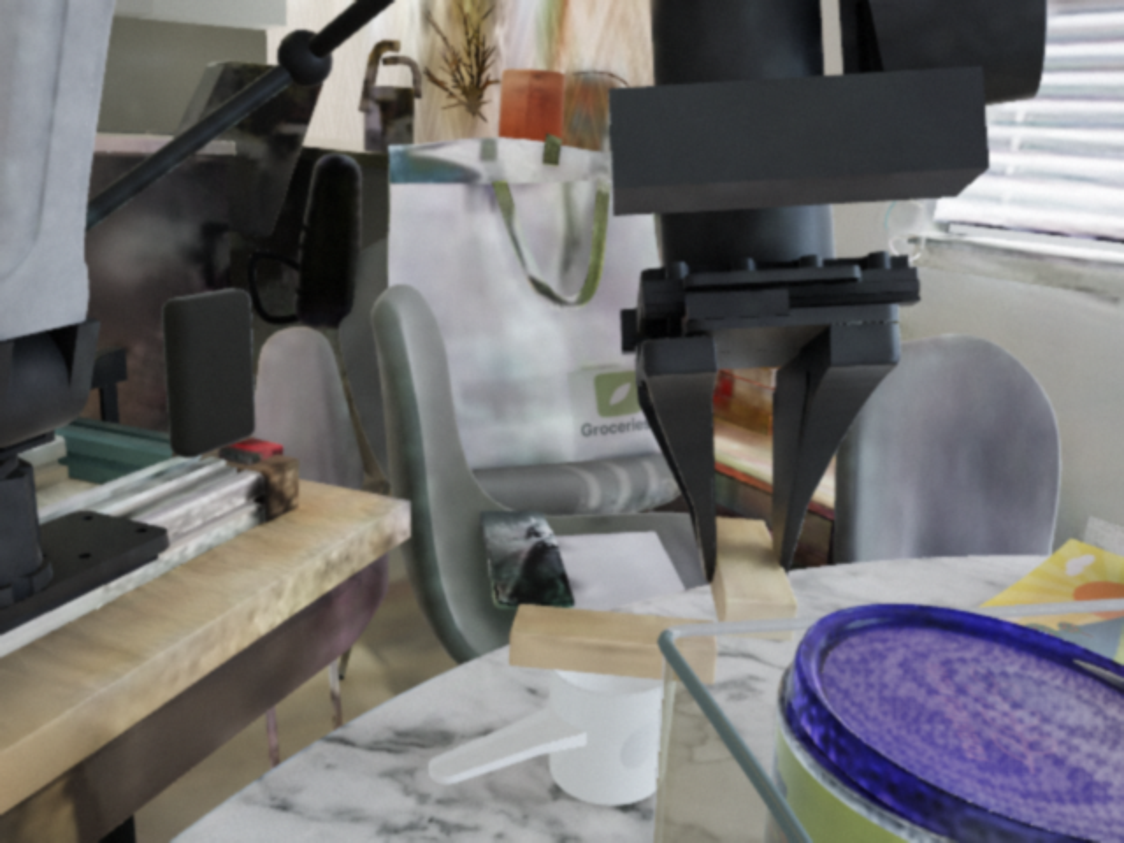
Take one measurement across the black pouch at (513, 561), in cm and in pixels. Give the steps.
Real span ≈ 9.1 cm
Edge pixels: (488, 566), (560, 553)
Span in pixels = √((560 - 488)² + (566 - 553)²) = 73 px
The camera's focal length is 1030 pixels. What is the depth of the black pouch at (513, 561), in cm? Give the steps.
Depth = focal length × real span / span in pixels = 1030 × 9.1 / 73 = 128.4 cm
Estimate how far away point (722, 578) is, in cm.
35.9
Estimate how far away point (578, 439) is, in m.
1.652
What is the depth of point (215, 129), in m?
1.010
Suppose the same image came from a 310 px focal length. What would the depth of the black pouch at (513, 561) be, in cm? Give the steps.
Depth = focal length × real span / span in pixels = 310 × 9.1 / 73 = 38.6 cm
